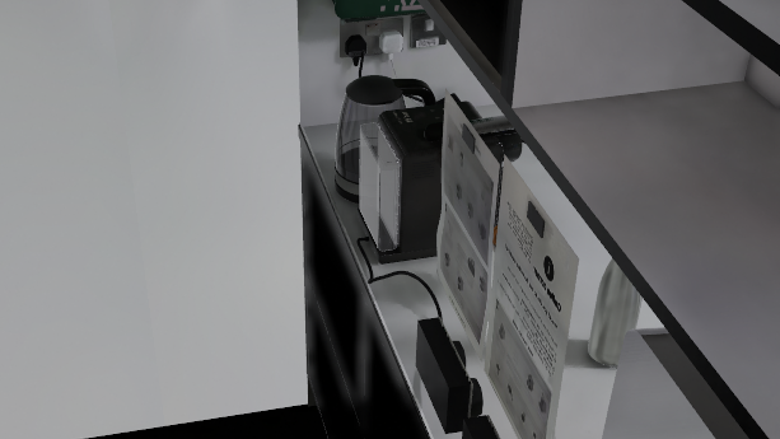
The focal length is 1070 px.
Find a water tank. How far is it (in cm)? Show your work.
Location: (374, 176)
Edge pixels: (379, 124), (379, 251)
Apparent size = 251 - 124 = 127 px
Actual size: about 24.3 cm
Depth = focal length * actual size / apparent size = 1070 * 24.3 / 127 = 204.7 cm
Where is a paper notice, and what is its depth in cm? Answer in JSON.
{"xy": [479, 185], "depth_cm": 127.4}
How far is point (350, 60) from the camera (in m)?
2.440
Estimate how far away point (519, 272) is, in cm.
117.5
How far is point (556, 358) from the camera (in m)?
1.100
